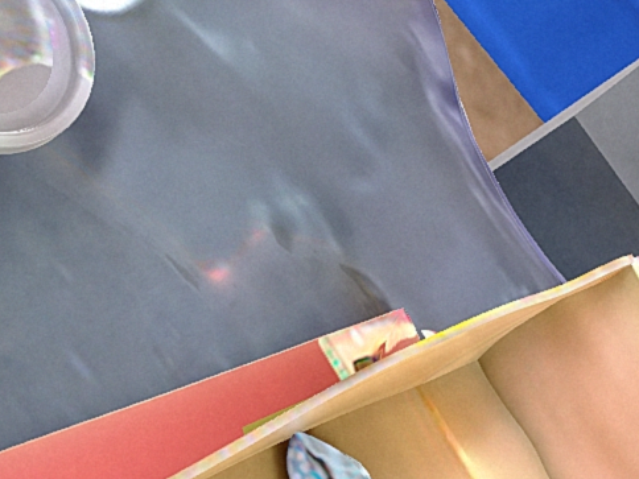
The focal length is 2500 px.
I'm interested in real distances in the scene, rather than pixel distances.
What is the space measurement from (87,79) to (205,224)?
0.396 feet

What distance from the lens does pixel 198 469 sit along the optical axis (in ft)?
2.409

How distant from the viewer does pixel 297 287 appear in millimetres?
983

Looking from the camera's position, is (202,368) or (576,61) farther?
(576,61)

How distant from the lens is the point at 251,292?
38.13 inches

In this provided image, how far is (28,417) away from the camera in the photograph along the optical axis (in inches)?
34.97

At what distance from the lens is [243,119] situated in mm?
1002

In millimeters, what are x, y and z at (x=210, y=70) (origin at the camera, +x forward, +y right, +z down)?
(1002, -44, -68)

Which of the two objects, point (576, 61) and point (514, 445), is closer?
point (514, 445)

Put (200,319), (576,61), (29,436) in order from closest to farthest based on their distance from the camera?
(29,436) → (200,319) → (576,61)

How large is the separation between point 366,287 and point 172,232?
90mm

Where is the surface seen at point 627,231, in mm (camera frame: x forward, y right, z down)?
(1140, 141, -4)

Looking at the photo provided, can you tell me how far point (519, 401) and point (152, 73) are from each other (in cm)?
19.8

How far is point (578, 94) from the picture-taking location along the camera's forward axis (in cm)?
217.4

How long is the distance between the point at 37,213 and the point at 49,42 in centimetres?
8.3

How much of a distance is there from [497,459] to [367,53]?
217mm

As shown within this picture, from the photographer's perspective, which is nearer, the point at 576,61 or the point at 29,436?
the point at 29,436

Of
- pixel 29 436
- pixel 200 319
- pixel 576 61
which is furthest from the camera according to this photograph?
pixel 576 61

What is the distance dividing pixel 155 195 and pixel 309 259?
0.071 m

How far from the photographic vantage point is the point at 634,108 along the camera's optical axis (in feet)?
3.786

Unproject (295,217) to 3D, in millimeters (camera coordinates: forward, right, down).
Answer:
(997, -10, -9)

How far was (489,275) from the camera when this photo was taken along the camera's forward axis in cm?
104.4

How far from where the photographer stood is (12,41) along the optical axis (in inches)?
33.81
